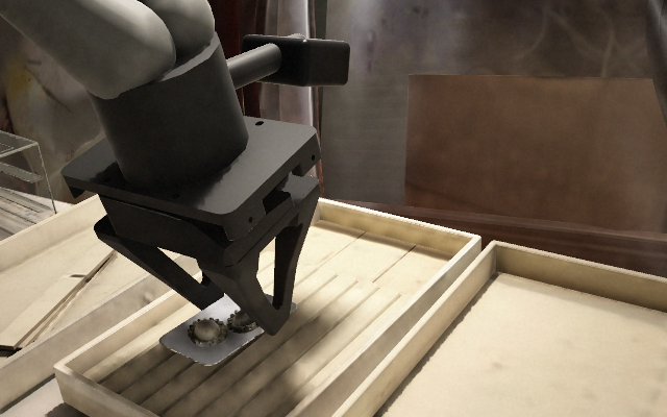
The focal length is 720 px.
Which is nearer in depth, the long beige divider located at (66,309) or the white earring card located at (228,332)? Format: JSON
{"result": "white earring card"}
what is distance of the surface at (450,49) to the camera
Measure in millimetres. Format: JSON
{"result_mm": 689}
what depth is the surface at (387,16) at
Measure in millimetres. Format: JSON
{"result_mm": 723}
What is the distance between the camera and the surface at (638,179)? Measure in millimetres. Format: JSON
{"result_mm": 526}
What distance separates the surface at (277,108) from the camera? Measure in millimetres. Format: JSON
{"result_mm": 652}
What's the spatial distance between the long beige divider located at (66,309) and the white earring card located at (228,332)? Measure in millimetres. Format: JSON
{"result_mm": 140}
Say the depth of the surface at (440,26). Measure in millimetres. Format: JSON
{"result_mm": 689}
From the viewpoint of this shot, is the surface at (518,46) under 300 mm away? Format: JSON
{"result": false}
